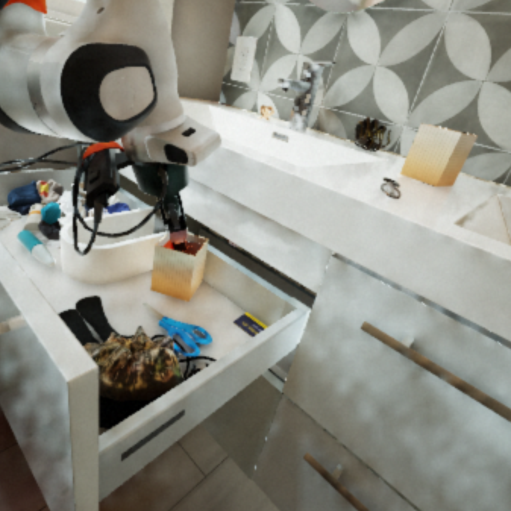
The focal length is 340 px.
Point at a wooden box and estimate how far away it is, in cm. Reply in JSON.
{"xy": [432, 150], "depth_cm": 52.4}
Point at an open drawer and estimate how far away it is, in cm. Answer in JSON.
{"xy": [17, 317], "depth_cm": 24.1}
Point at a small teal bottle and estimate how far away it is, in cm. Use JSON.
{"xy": [28, 240], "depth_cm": 60.6}
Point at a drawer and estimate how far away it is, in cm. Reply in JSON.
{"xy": [335, 505], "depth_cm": 48.8}
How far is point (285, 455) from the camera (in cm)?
53.9
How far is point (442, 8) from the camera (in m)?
0.69
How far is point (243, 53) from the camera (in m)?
1.03
